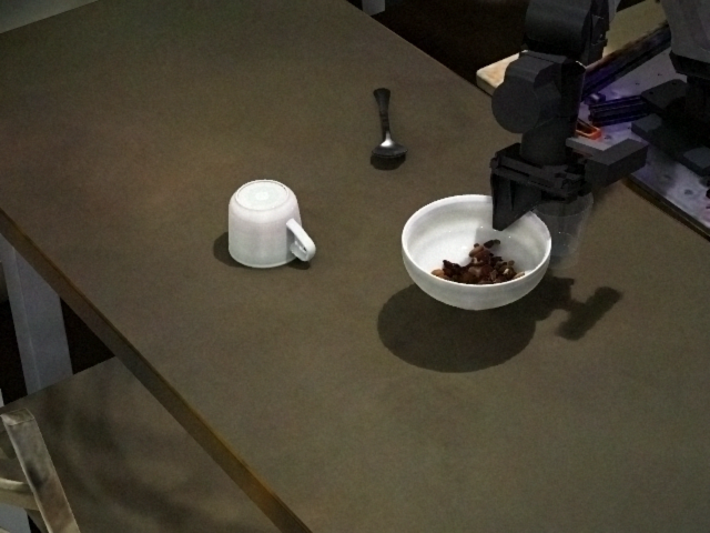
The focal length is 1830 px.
The estimated distance from the white bowl located at (433, 223) to the surface at (331, 372) is 0.21 m.
The white cup located at (256, 244) lies at roughly 2.12 m from the camera.
As the crow flies, the white cup located at (256, 244) to the metal spoon located at (387, 149) is 0.29 m.
The distance between the lens and the white bowl located at (433, 223) is 2.05 m.
Looking through the camera, the metal spoon located at (387, 149) is about 2.33 m away.
The camera sees the surface at (19, 218) at a depth of 2.25 m.
The distance of the surface at (114, 42) from the surface at (19, 218) is about 0.44 m.
Measured in 3D, the distance from the surface at (154, 197) to the surface at (620, 260) is 0.58 m.
